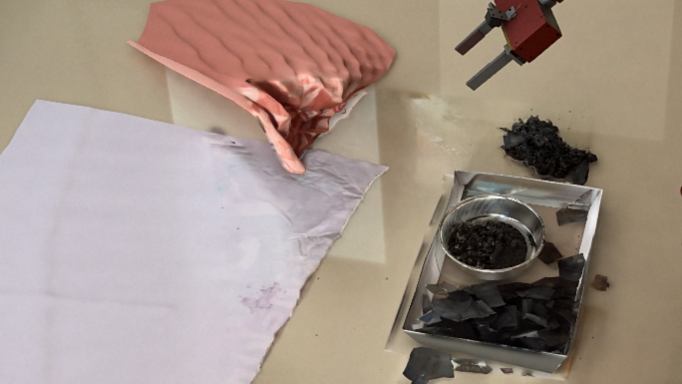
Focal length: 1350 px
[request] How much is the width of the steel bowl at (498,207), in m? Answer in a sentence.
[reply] I'd say 0.21 m.
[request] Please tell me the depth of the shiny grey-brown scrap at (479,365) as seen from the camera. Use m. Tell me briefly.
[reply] Estimated at 2.46 m.
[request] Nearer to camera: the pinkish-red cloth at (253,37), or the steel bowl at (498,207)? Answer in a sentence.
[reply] The steel bowl is in front.
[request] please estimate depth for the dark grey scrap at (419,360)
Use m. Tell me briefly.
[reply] About 2.48 m.
